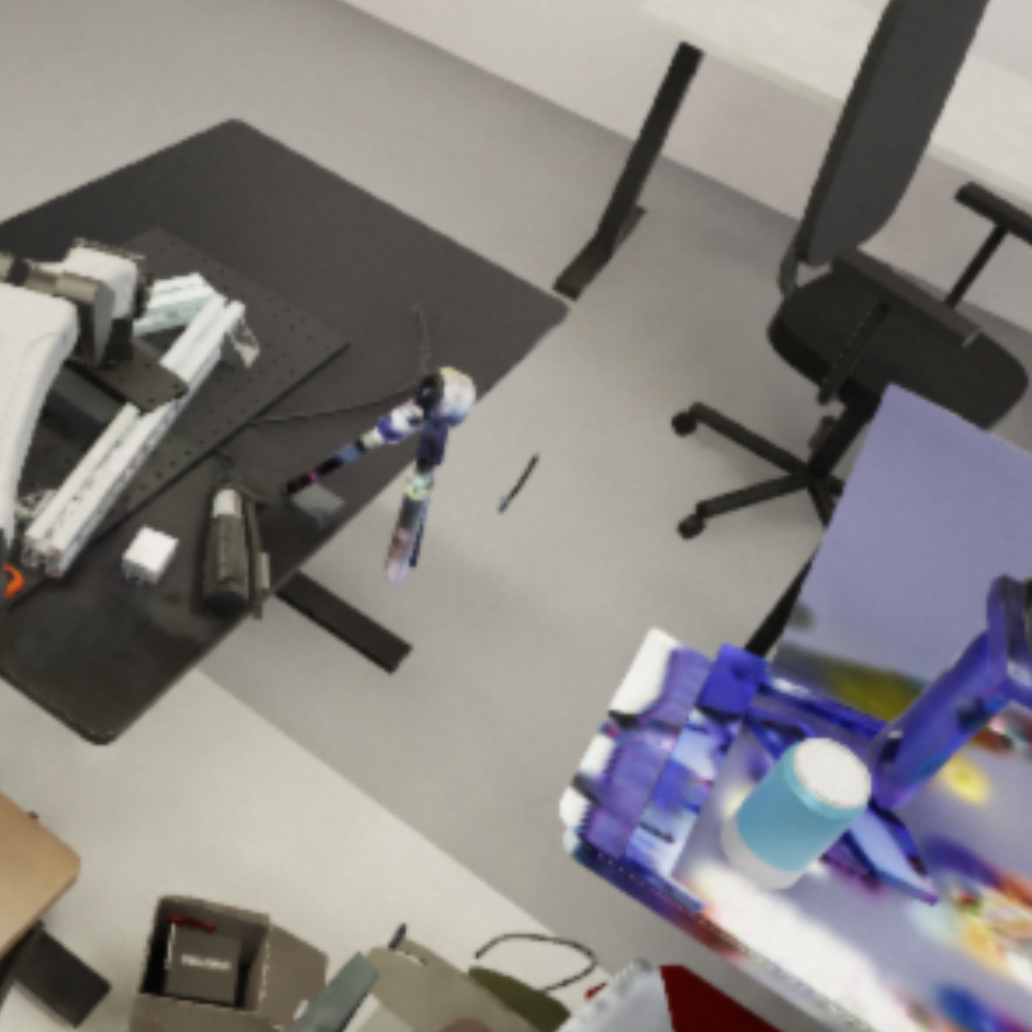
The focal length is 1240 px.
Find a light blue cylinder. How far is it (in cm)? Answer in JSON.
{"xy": [760, 837], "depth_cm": 104.3}
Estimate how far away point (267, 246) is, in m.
1.652
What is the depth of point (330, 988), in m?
1.260
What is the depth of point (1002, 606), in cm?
102.3
